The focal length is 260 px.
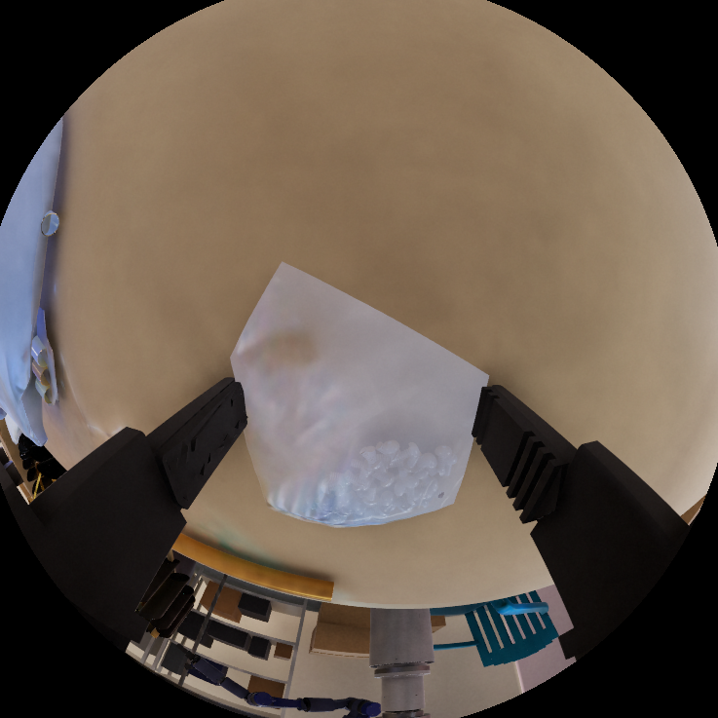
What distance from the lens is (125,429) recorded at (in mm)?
32

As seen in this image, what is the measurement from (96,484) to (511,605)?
1.142 meters

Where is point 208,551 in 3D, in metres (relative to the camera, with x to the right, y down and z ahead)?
(-0.084, 0.109, 0.101)

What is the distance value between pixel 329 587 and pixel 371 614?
0.670 m

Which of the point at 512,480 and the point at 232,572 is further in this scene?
the point at 232,572

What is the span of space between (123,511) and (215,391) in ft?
0.133

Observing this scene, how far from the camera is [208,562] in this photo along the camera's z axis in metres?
0.096

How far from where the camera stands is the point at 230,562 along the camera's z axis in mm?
100

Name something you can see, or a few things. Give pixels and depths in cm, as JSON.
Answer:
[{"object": "teal chair", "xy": [509, 603], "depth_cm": 51.6}, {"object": "copper-orange tube", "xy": [188, 545], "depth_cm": 9.9}]

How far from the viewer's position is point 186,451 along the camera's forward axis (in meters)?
0.041

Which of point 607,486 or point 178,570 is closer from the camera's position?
point 607,486

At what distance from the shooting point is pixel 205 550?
0.100 metres

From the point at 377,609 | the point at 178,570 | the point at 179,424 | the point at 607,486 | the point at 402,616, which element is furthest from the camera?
the point at 377,609

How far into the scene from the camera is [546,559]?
0.102ft

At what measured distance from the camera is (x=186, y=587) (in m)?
0.276

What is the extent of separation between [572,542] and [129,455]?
76 mm

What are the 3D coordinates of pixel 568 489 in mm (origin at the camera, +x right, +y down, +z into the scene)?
(37, 23, 32)

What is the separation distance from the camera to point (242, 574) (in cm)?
9.7
